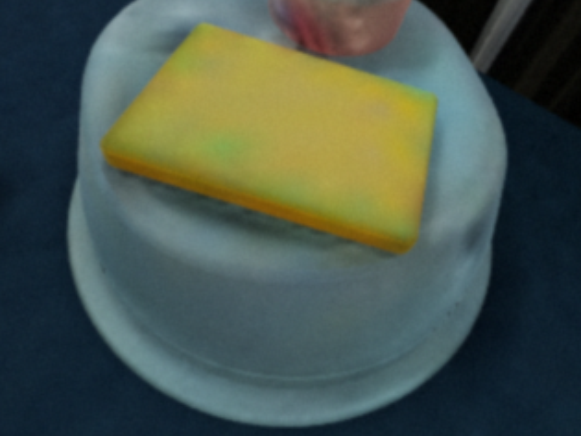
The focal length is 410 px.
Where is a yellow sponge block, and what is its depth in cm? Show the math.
Position in the image: (299, 148)
Endpoints: (142, 89), (427, 177)
Apparent size = sqrt((427 - 142)^2 + (177 - 89)^2) = 298 px
Real size: about 10.3 cm
Distance from the camera = focal length * real size / apparent size = 410 * 10.3 / 298 = 14.2 cm
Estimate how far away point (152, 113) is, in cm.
13.9
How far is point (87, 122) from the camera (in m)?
0.151
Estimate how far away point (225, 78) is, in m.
0.153
